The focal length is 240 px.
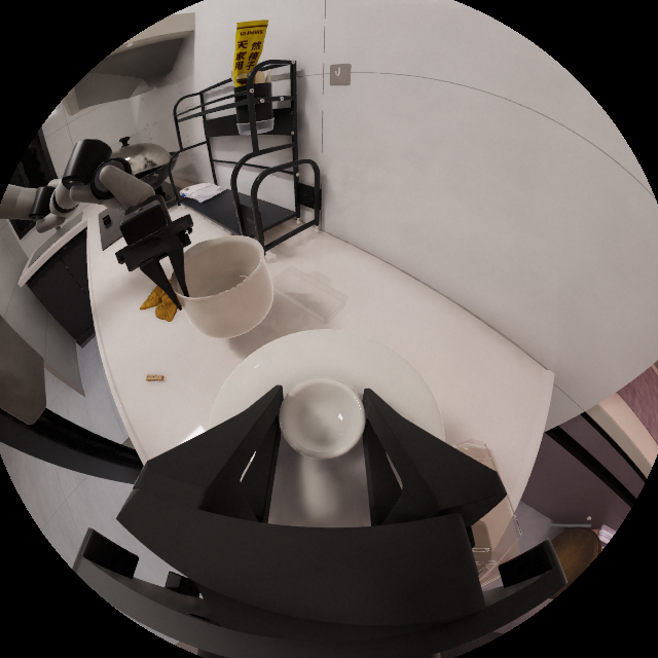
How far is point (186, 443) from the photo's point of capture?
5.0cm

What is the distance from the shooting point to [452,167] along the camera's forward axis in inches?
11.18

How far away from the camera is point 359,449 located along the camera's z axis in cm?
10.7

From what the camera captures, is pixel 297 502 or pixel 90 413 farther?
pixel 90 413

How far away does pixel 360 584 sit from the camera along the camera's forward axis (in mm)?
23

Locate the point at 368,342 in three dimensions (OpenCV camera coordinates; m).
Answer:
(0.025, 0.009, 0.153)

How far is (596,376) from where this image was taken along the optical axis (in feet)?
0.841

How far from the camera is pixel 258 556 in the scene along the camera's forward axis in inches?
1.06

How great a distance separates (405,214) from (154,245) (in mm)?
408

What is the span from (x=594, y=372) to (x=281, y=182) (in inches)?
33.81

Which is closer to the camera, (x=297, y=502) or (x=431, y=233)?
(x=297, y=502)

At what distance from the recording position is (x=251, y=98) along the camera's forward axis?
0.279m

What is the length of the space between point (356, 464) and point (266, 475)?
4.3 centimetres

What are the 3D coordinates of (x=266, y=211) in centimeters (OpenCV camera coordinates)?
(-16.8, -31.8, 58.9)

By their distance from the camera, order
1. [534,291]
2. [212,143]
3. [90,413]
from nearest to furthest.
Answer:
[534,291] < [212,143] < [90,413]

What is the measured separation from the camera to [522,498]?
2.362ft

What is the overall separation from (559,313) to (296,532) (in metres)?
0.478
